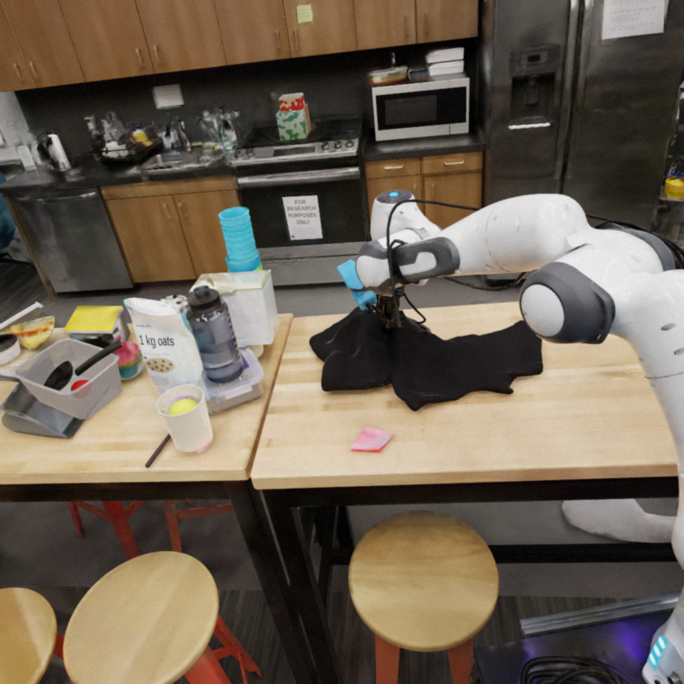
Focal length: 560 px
### What is the direct line distance between the white cup at [191, 439] and the stool at [436, 569]? No need to be exact. Don't use digits.
Sixty-one centimetres

### Does the white cup at [191, 439] appear deeper in the image than pixel [31, 578]?
No

### Need depth of the white food bag at [166, 336] from the camera. No need to be exact. Don't use digits.
One hundred seventeen centimetres

### Farther one, pixel [523, 440] or pixel [339, 582]?
Pixel [339, 582]

### Camera distance of the stool at [436, 569]? No need to be exact. Don't use digits.
One hundred twenty-four centimetres

### Depth to pixel [426, 382], please. No need to be exact. Don't use digits.
One hundred twenty-seven centimetres

### How far away does pixel [478, 565] sit from the point where this was shot? No need to be exact. Don't use digits.
One hundred twenty-four centimetres

